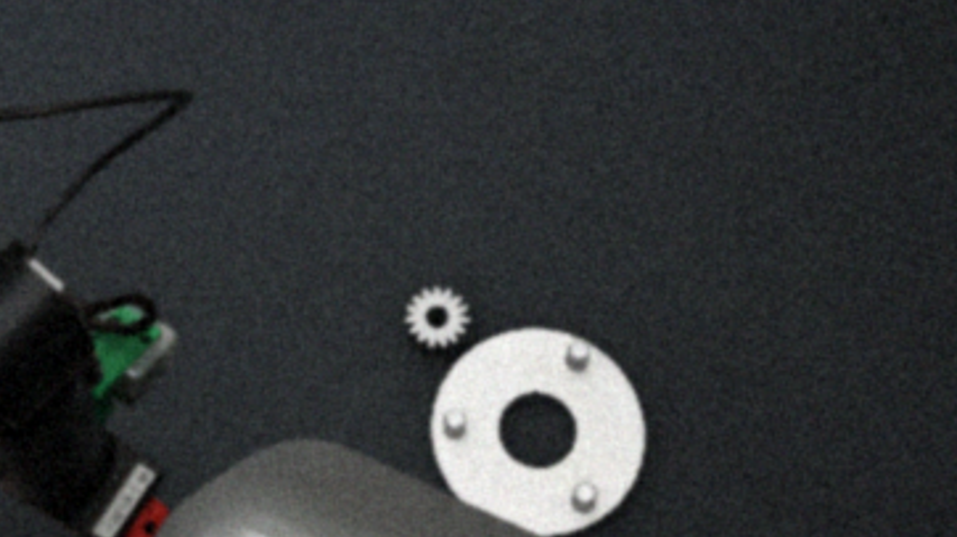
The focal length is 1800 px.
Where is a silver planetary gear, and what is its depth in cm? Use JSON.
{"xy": [416, 331], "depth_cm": 119.2}
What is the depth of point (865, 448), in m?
1.16
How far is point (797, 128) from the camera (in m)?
1.25
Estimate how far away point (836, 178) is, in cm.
123.6
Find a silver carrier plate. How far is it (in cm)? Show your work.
Position in the image: (612, 456)
Edges: (442, 383), (636, 472)
Apparent size = √((636 − 442)² + (472 − 383)²) = 213 px
Physical size ≈ 13.7 cm
Distance from the camera = focal length × physical size / apparent size = 1800 × 13.7 / 213 = 115.8 cm
